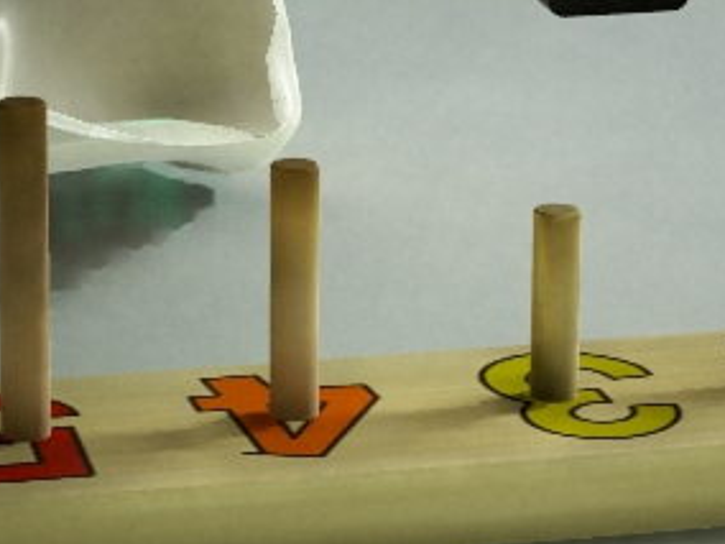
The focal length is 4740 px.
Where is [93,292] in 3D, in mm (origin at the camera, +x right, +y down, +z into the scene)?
(-46, 4, 816)

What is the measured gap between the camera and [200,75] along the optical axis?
0.837 meters

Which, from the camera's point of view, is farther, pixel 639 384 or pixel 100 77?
pixel 100 77

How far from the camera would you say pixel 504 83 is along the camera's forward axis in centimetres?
96.0

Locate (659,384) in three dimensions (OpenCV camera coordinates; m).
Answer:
(0.046, 0.017, 0.728)

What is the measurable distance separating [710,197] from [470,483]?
201 mm

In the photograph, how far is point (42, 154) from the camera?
686 millimetres

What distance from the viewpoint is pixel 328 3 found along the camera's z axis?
40.27 inches

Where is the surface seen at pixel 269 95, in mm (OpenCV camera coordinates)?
(-16, -31, 838)

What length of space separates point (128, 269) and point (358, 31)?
18.2 cm

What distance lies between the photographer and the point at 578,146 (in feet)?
2.997

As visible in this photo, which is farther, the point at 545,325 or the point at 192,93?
the point at 192,93

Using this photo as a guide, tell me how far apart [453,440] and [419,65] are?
11.05 inches

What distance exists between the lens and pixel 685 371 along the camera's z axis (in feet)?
2.409

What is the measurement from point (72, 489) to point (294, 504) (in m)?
0.032

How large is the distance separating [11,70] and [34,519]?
0.165 m

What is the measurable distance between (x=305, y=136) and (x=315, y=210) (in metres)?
0.218

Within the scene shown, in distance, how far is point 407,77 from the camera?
3.158ft

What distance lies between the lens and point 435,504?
69.0 centimetres

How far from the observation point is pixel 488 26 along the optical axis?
1.006 meters
